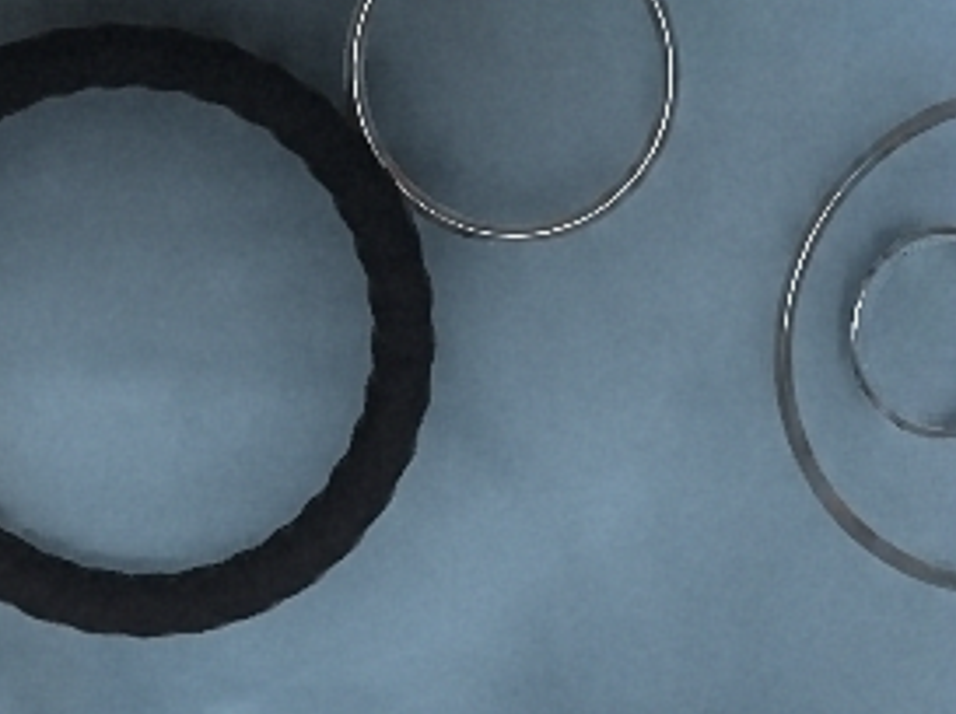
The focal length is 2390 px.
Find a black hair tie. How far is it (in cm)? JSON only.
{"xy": [113, 610], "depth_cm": 21.8}
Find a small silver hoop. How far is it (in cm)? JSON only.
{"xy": [667, 33], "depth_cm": 21.5}
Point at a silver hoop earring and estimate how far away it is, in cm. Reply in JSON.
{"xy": [863, 166], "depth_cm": 21.9}
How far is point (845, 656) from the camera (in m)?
0.223
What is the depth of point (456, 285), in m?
0.225
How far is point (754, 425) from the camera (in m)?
0.227
